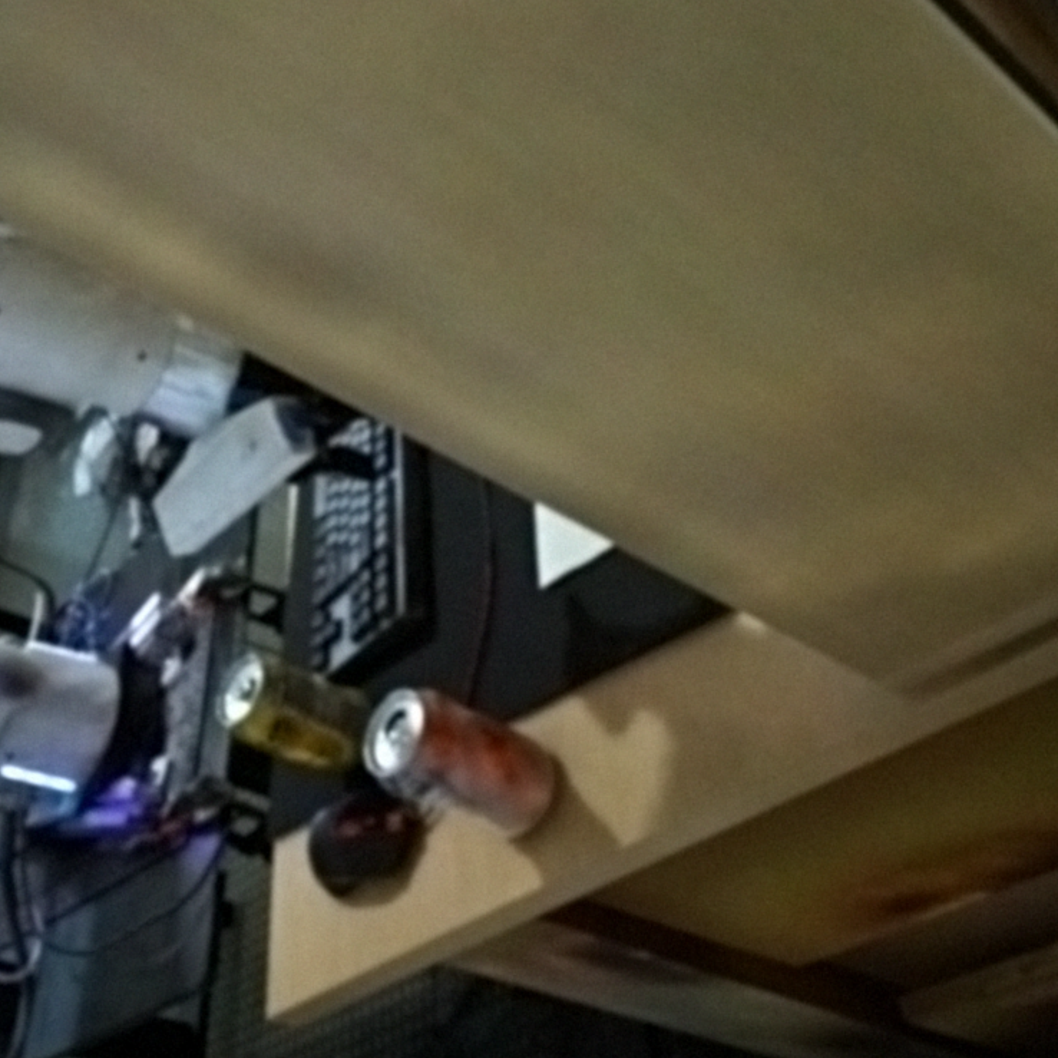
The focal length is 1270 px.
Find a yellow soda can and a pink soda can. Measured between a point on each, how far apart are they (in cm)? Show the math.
Yellow soda can: pixel (307, 736), depth ~ 97.2 cm
Pink soda can: pixel (436, 744), depth ~ 77.7 cm
Offset in the image plane ~ 10.9 cm
Depth offset = 97.2 - 77.7 = 19.5 cm
Straight-line distance = sqrt(offset in the image plane**2 + depth offset**2) = sqrt(10.9**2 + 19.5**2) = 22.3 cm
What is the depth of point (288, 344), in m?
0.47
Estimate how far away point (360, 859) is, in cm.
92.0
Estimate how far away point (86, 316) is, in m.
0.71
